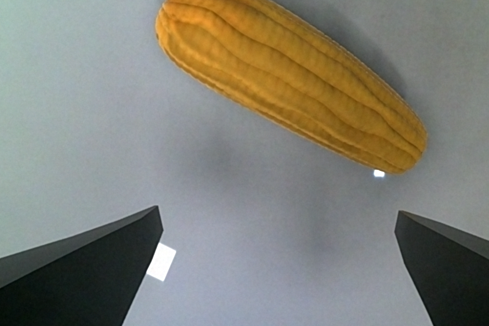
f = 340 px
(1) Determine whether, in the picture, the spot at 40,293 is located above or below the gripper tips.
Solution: below
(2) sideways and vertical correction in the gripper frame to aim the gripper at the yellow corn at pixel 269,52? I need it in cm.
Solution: left 0.5 cm, then up 4.9 cm
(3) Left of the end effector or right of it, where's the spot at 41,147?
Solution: left
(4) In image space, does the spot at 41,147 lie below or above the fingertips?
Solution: above
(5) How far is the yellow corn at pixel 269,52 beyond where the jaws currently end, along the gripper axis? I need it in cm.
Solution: 5.2 cm
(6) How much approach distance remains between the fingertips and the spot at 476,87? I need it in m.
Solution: 0.110 m
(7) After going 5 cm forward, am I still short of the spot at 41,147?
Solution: yep
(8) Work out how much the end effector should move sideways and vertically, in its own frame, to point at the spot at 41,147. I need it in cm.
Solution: left 19.1 cm, then down 1.6 cm
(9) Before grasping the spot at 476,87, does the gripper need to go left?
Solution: nope
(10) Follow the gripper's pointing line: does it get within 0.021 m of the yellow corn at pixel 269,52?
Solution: nope
